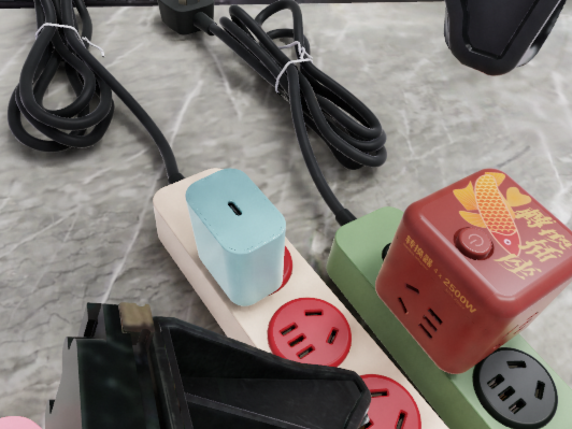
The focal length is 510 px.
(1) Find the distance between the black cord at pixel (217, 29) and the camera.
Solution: 39cm
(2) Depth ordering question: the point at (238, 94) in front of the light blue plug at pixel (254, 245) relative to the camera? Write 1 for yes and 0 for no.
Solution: 0
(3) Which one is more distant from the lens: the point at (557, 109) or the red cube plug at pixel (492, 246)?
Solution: the point at (557, 109)
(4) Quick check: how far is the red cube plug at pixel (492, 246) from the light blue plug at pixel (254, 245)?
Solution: 9cm
